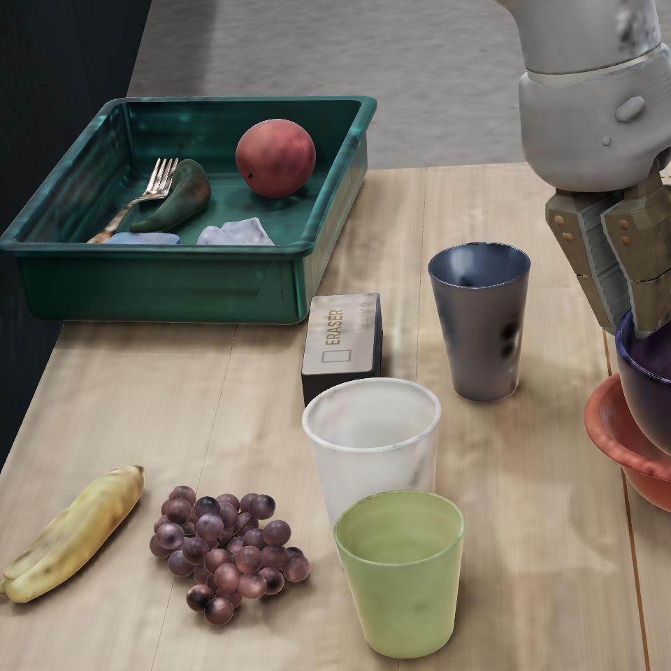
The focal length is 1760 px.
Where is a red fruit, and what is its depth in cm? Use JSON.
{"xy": [284, 161], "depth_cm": 160.8}
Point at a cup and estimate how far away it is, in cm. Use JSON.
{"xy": [490, 359], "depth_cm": 128.6}
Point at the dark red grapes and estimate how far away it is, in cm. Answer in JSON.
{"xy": [223, 568], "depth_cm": 109.2}
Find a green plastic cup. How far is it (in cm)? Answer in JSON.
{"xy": [382, 558], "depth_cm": 108.3}
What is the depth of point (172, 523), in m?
1.144
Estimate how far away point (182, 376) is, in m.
1.372
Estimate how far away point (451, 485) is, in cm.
121.6
